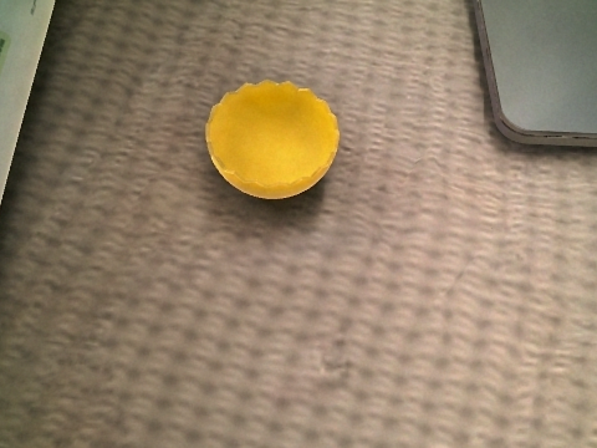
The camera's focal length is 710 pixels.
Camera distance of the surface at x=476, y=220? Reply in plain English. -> The distance from the camera to the surface at x=476, y=220 is 25.9 cm.
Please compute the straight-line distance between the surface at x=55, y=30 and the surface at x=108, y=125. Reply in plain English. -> Between the surface at x=55, y=30 and the surface at x=108, y=125, the distance is 5.6 cm.
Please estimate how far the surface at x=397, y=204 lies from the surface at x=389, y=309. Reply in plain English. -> The vector from the surface at x=397, y=204 to the surface at x=389, y=309 has a length of 4.3 cm.
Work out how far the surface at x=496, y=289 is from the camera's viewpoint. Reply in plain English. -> The distance between the lens and the surface at x=496, y=289 is 24.5 cm.
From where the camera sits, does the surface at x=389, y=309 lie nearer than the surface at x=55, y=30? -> yep
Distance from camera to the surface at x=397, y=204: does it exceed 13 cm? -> yep
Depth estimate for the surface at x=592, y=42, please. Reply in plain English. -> The surface at x=592, y=42 is at a depth of 28.5 cm.
